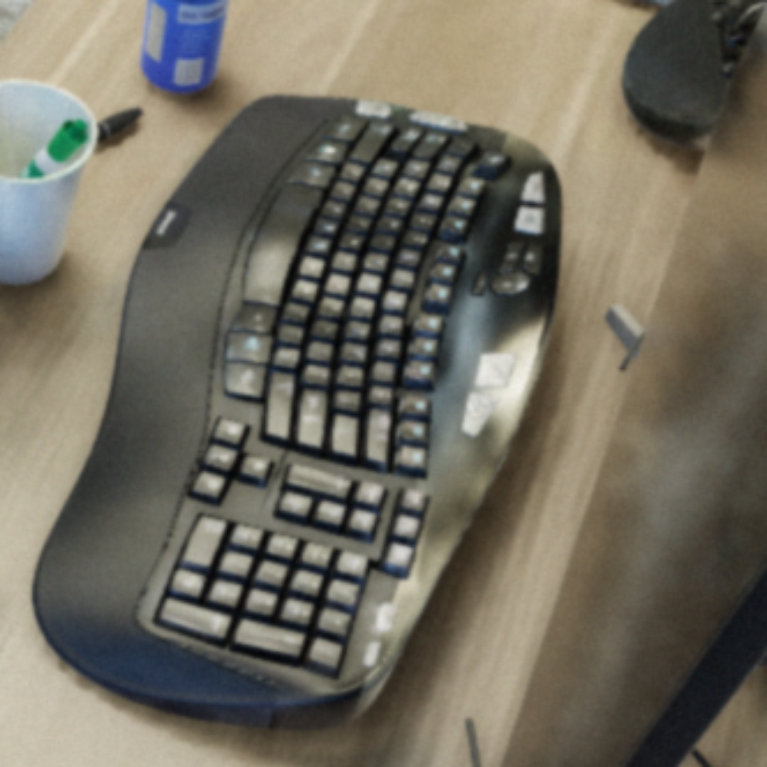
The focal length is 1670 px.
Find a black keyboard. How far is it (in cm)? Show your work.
Position in the image: (195, 511)
Opposite edges: (118, 352), (496, 473)
Size in the image = sqrt((496 - 118)^2 + (473 - 352)^2) = 397 px
Actual size ≈ 23.2 cm
Depth = focal length * actual size / size in the image = 1670 * 23.2 / 397 = 97.6 cm
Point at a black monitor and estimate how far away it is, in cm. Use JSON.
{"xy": [698, 581], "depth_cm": 45.6}
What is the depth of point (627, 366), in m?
1.061
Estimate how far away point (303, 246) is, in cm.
105.1
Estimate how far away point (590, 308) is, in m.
1.092
